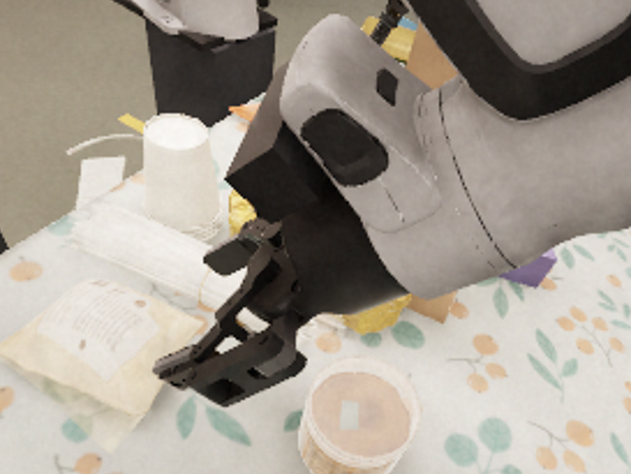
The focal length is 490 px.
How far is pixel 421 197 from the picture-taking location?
187mm

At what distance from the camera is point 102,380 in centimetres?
36.6

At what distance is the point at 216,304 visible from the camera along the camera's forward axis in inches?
17.17

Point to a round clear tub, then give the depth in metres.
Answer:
(315, 458), 0.333 metres

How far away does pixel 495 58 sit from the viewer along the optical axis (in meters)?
0.149

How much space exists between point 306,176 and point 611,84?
0.106 m

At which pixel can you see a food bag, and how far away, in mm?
(98, 387), 367 mm

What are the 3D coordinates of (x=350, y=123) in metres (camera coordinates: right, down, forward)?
(0.014, -0.038, 0.180)

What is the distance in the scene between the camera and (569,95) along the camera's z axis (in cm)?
15.2

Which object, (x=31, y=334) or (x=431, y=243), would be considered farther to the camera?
(x=31, y=334)

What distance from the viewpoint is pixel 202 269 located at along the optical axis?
1.458ft

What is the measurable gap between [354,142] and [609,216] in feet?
0.322

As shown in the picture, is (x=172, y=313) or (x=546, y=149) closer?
(x=546, y=149)

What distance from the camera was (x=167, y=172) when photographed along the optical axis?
462 millimetres

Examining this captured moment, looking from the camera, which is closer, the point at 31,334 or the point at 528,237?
the point at 528,237

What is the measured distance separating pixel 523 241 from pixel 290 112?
0.332ft

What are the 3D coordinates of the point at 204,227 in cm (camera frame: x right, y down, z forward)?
(-10.3, -0.3, 50.7)

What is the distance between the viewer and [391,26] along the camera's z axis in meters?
0.732

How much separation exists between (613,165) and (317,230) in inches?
4.83
